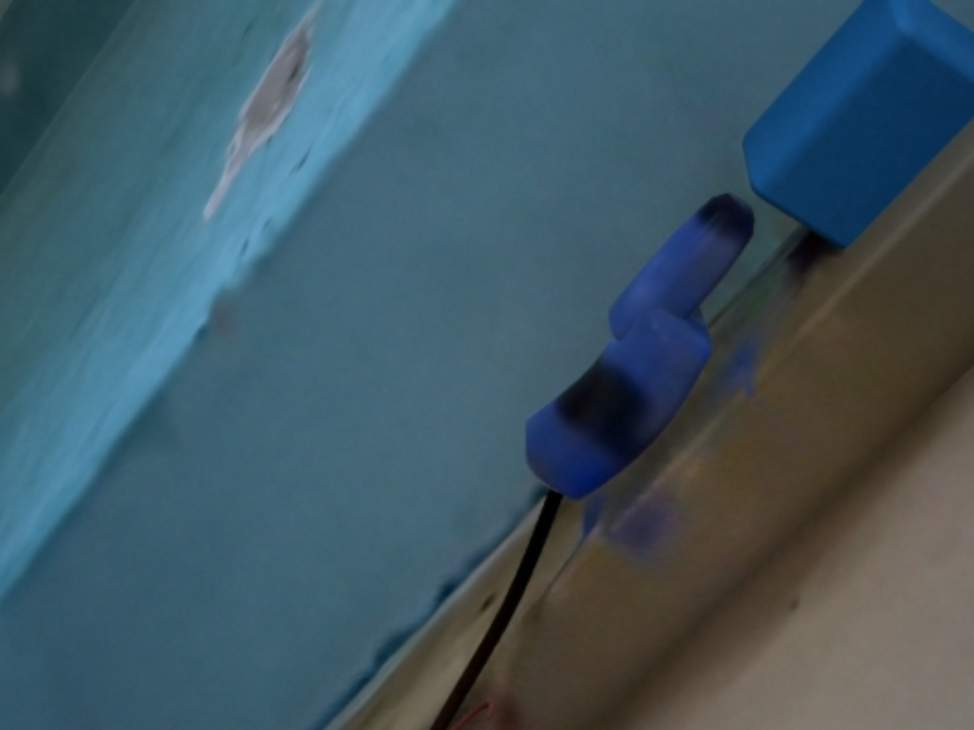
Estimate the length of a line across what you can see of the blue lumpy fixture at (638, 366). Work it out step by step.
True span ≈ 8.6 cm
Opposite edges: (549, 488), (753, 211)
Apparent span = √((753 − 549)² + (488 − 211)²) = 344 px
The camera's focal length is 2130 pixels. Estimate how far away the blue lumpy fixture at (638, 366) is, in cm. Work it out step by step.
Distance = focal length × true span ÷ apparent span = 2130 × 8.6 ÷ 344 = 53.2 cm
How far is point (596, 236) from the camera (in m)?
0.550
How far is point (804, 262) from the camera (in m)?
0.534
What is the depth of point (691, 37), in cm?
51.6
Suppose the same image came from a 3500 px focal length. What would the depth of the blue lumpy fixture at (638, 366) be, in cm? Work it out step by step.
Distance = focal length × true span ÷ apparent span = 3500 × 8.6 ÷ 344 = 87.5 cm
